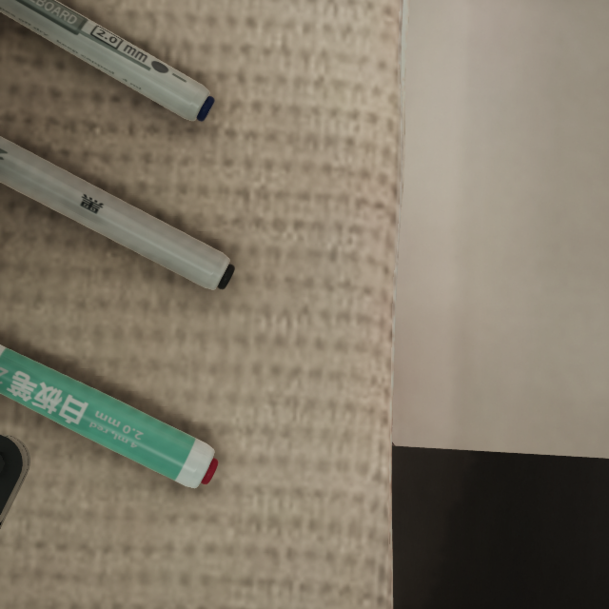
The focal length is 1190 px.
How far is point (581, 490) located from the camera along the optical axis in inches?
24.55

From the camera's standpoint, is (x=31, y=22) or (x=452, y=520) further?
(x=452, y=520)

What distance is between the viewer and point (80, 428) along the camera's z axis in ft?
1.439

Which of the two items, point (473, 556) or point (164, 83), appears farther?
point (473, 556)

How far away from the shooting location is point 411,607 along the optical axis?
3.030 ft

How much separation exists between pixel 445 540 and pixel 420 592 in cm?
7.1

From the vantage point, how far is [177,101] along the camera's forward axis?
0.458 m

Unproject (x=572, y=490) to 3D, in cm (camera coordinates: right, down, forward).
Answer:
(14.3, 10.0, 63.6)

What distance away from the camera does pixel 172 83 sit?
1.499 ft

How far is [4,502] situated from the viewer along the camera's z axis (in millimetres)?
238

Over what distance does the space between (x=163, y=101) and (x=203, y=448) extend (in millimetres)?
135

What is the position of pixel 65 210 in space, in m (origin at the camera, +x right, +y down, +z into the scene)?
(-0.090, -0.035, 0.449)

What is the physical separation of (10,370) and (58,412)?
0.023m

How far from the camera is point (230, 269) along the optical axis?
0.456m

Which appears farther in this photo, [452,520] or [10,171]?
[452,520]

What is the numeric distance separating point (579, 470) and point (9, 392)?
0.325m

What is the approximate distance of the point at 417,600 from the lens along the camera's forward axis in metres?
0.910

